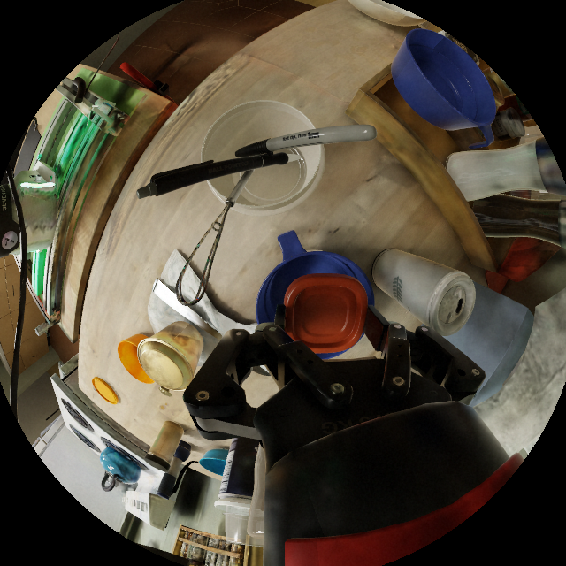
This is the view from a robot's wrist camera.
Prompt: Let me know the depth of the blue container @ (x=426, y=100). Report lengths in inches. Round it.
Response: 3 inches

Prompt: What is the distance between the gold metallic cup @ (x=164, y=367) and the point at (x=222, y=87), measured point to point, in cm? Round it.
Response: 32 centimetres

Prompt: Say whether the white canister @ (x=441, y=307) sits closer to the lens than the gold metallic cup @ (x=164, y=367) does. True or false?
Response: true

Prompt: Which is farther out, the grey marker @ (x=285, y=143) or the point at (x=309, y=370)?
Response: the grey marker @ (x=285, y=143)

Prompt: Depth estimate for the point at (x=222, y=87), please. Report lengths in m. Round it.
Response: 0.15 metres

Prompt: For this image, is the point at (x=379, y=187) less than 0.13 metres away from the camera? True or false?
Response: false

